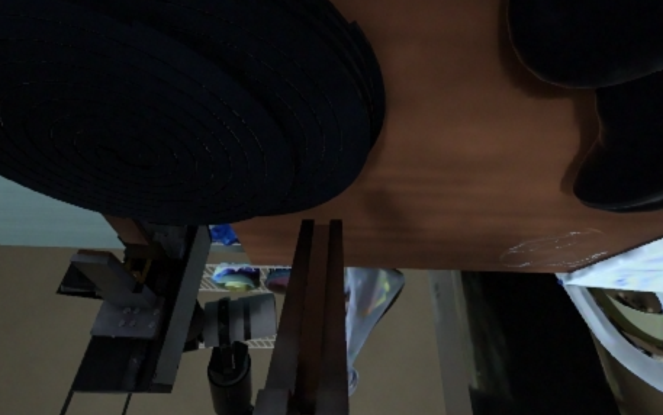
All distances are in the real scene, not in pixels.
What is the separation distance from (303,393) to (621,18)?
10.5 centimetres

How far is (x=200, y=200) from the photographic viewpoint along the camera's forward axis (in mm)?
148

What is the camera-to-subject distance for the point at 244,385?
52.8cm

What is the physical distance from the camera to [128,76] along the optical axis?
88 mm

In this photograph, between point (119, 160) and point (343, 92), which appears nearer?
point (343, 92)

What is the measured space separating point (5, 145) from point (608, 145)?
21.8 centimetres

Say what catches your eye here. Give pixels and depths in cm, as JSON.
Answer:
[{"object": "black ridged disc", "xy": [128, 95], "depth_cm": 9.4}]

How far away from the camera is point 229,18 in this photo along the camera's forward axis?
7.5cm

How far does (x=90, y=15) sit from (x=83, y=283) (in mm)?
224

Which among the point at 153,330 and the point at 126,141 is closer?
the point at 126,141

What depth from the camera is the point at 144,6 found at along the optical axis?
0.244 feet

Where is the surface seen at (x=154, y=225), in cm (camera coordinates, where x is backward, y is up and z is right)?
(-26.7, -1.2, -13.9)

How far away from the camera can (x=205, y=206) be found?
0.502 ft

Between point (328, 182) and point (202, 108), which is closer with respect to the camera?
point (202, 108)

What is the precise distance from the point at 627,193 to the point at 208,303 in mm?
444

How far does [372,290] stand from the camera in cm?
122.1

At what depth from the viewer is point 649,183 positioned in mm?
116

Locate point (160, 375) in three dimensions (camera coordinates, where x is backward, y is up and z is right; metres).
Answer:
(-0.256, -0.119, -0.123)
